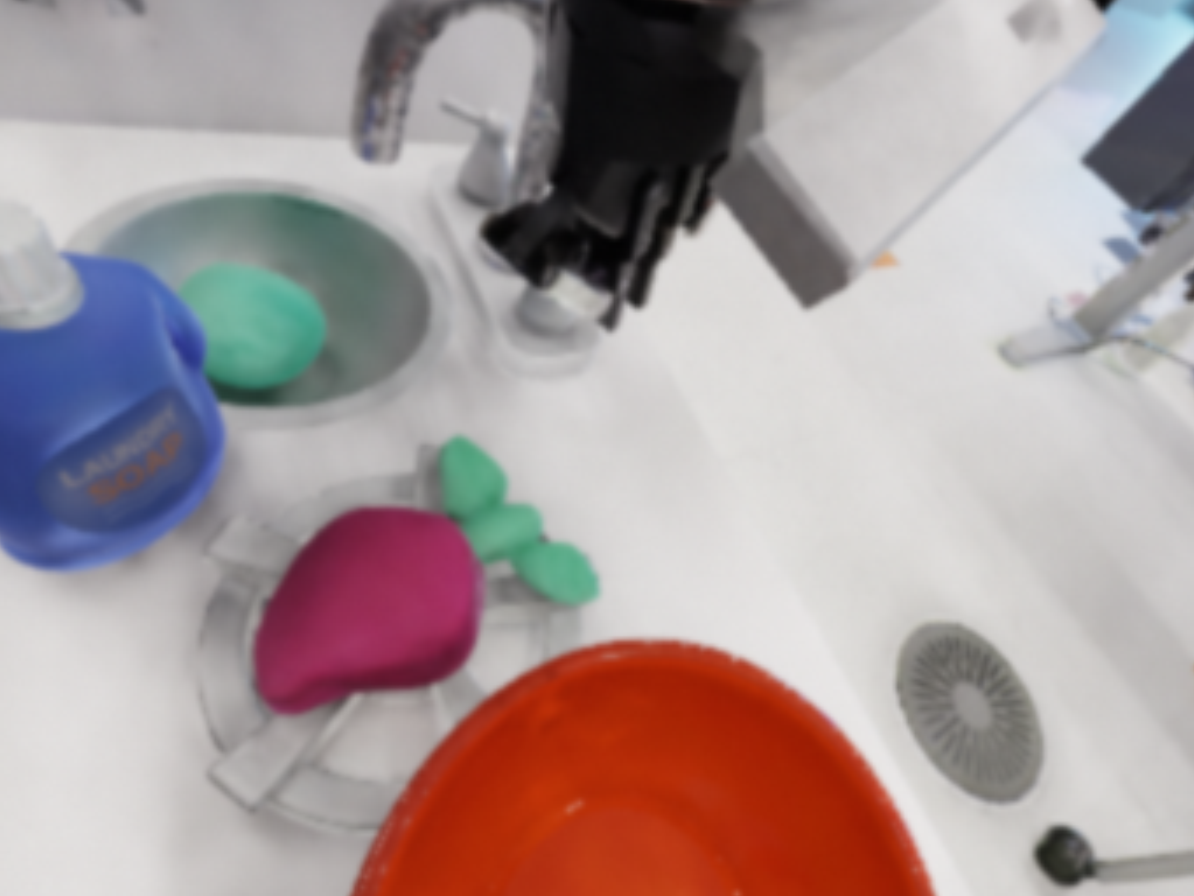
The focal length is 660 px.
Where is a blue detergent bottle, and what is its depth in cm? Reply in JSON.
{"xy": [92, 460], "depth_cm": 19.0}
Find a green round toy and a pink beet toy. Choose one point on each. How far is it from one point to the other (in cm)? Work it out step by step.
Green round toy: at (264, 348), depth ≈ 32.0 cm
Pink beet toy: at (376, 579), depth ≈ 20.3 cm
Offset across the image ≈ 13.5 cm
Depth offset = 32.0 − 20.3 = 11.7 cm
Distance = √(offset across the image² + depth offset²) = √(13.5² + 11.7²) = 17.9 cm
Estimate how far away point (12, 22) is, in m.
0.294
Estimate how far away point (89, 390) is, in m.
0.176
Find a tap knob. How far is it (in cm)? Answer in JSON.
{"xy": [484, 159], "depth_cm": 36.5}
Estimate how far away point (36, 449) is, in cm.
17.6
